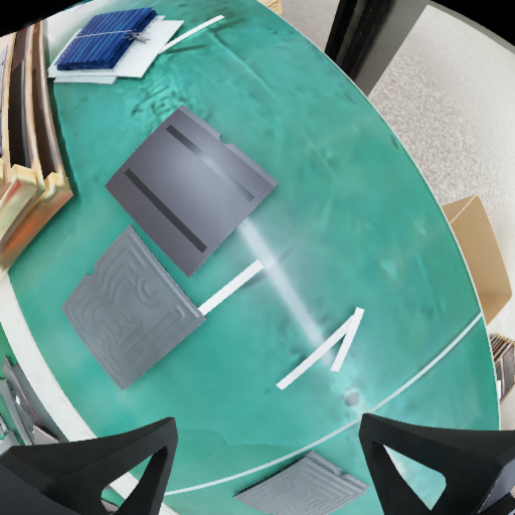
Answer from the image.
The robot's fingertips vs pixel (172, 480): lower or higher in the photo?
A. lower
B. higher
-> B.
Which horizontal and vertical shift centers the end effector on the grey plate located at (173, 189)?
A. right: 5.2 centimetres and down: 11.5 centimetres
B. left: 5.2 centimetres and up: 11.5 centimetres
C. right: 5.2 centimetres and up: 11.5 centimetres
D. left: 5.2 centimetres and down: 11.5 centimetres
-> B.
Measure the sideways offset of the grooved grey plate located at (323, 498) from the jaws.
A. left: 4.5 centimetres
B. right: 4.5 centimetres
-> B.
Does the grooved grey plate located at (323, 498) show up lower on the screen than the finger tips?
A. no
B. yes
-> B.
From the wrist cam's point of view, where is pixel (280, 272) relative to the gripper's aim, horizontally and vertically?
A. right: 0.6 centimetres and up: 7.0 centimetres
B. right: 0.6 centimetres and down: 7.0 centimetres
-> A.
